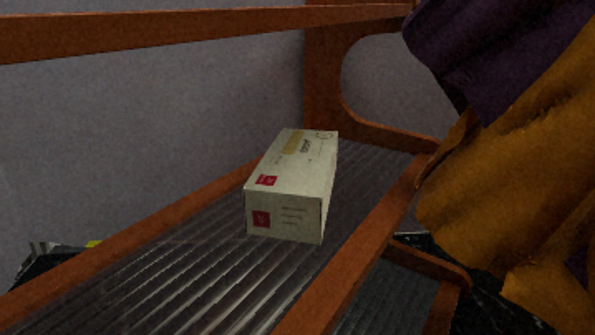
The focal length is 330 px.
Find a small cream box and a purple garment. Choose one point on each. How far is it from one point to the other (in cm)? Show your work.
Small cream box: pixel (284, 201), depth ≈ 20.2 cm
Purple garment: pixel (479, 63), depth ≈ 20.4 cm
Difference in the image plane ≈ 14.6 cm
Depth difference = 20.4 - 20.2 = 0.2 cm
Total distance = √(difference in the image plane² + depth difference²) = √(14.6² + 0.2²) = 14.6 cm
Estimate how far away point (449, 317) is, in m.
0.304
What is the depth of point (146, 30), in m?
0.097
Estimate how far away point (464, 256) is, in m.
0.197
